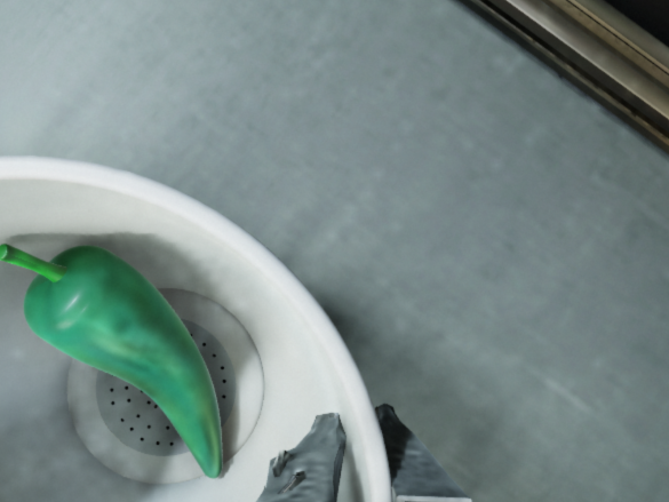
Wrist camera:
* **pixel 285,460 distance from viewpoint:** 10.4cm
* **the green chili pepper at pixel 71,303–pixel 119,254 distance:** 3.7cm
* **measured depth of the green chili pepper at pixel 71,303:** 14.6cm
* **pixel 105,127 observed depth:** 20.9cm
